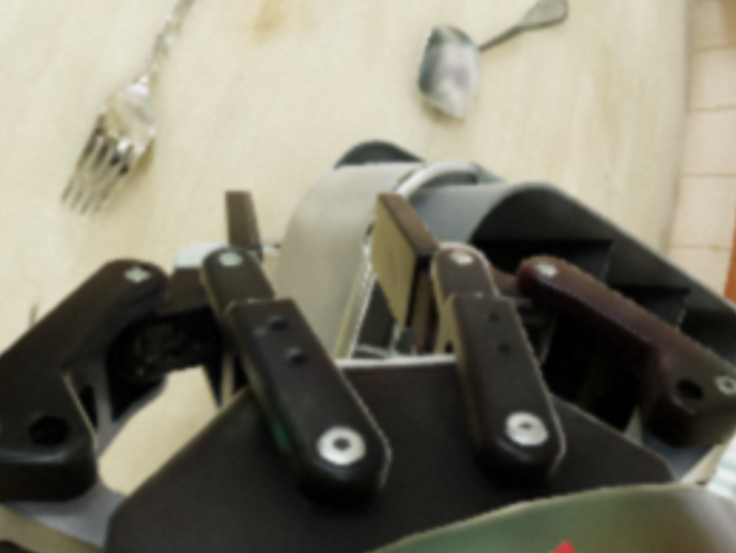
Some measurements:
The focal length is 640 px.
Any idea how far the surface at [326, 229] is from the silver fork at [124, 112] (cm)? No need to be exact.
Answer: 11
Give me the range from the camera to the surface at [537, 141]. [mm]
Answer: 467
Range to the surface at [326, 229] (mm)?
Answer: 256
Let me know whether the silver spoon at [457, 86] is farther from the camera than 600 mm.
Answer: No
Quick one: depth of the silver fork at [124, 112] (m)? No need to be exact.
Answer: 0.27
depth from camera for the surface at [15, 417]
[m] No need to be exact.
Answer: 0.07
